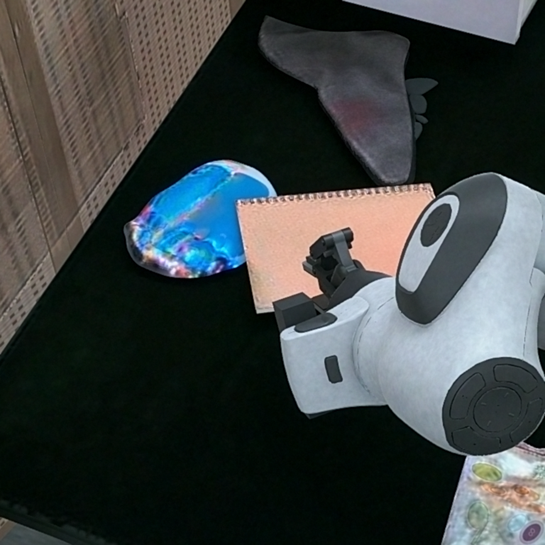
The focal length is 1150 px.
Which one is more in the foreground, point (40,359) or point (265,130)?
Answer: Point (40,359) sits closer.
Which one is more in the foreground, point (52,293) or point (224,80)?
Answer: Point (52,293) sits closer.
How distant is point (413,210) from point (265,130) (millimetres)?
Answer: ~210 millimetres
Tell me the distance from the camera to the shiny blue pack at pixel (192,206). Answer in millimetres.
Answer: About 1186 millimetres from the camera.
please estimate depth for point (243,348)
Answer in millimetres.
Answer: 1096 millimetres.
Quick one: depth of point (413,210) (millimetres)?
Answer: Estimated at 1185 millimetres.
